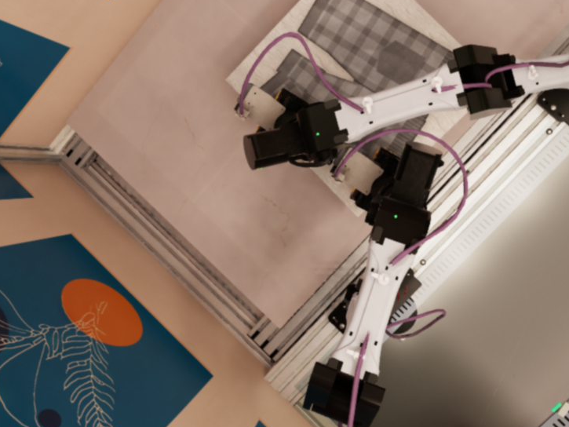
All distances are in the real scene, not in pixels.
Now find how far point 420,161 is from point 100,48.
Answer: 0.773 m
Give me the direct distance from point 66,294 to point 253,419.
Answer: 0.418 m
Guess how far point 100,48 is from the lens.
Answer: 1.080 m
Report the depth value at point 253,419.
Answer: 0.967 m
